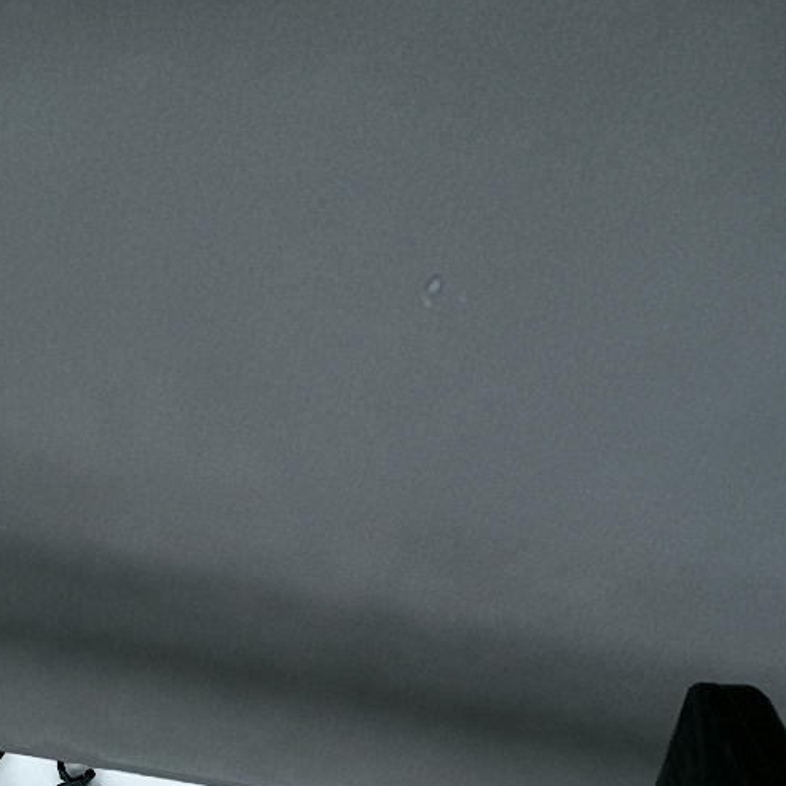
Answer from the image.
<question>How far does the arm still need to advance before the fingertips are even with the spot at pixel column 198, row 184?</question>
<answer>42.5 cm</answer>
<question>Moving forward 18 cm along where it's aimed, does the hand stay short of the spot at pixel column 526, row 233?</question>
<answer>yes</answer>
<question>State the lateral offset of the spot at pixel column 174, row 310 with respect to the gripper tips.</question>
<answer>left by 9.8 cm</answer>
<question>Estimate how much forward motion is left before the fingertips come level with the spot at pixel column 174, row 310.</question>
<answer>41.4 cm</answer>
<question>How much left-right adjustment before the fingers are lined up with the spot at pixel column 526, row 233?</question>
<answer>right by 11.9 cm</answer>
<question>Left or right of the gripper: the spot at pixel column 198, row 184?</question>
<answer>left</answer>
